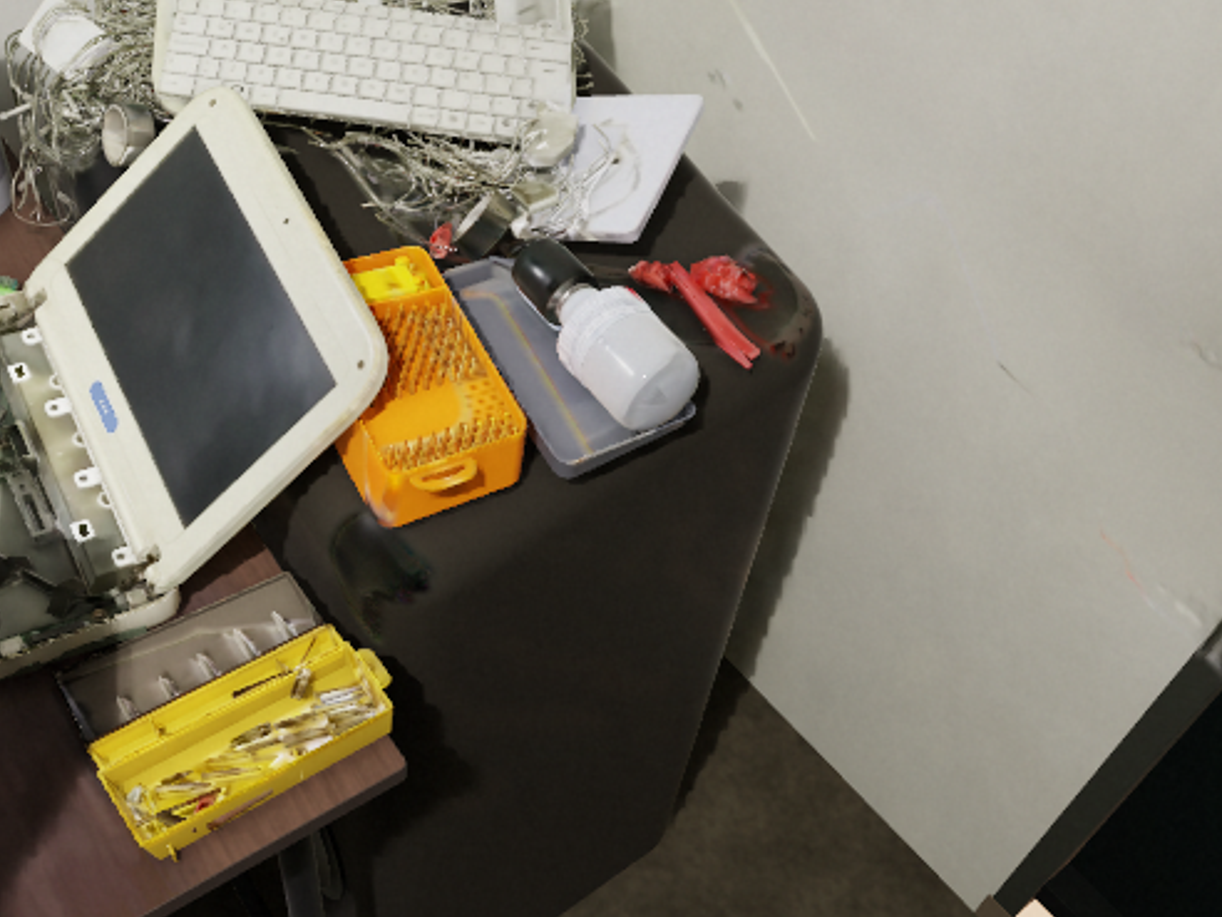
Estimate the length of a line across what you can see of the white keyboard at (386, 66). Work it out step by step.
True size ~ 25.2 cm
Edges: (171, 38), (570, 91)
Size in pixels = sqrt((570 - 171)**2 + (91 - 38)**2) = 403 px
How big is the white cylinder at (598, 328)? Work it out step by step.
True size ~ 13.9 cm
Edges: (521, 250), (680, 410)
Size in pixels = sqrt((680 - 521)**2 + (410 - 250)**2) = 226 px
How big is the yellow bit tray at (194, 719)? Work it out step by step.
True size ~ 16.2 cm
Edges: (119, 811), (377, 657)
Size in pixels = sqrt((377 - 119)**2 + (811 - 657)**2) = 300 px
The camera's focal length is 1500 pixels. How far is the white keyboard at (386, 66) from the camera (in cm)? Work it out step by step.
Depth = focal length * true size / size in pixels = 1500 * 25.2 / 403 = 93.8 cm
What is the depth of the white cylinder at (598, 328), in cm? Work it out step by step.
Depth = focal length * true size / size in pixels = 1500 * 13.9 / 226 = 92.3 cm
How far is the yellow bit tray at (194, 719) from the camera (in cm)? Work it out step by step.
Depth = focal length * true size / size in pixels = 1500 * 16.2 / 300 = 81.0 cm
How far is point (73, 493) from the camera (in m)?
0.894
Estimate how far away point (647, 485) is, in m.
0.941
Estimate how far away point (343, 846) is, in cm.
123.3
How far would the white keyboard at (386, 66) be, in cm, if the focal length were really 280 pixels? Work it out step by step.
Depth = focal length * true size / size in pixels = 280 * 25.2 / 403 = 17.5 cm
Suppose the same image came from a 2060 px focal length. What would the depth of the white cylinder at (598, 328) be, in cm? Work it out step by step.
Depth = focal length * true size / size in pixels = 2060 * 13.9 / 226 = 126.7 cm
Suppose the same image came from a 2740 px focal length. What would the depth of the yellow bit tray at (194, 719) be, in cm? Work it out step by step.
Depth = focal length * true size / size in pixels = 2740 * 16.2 / 300 = 148.0 cm
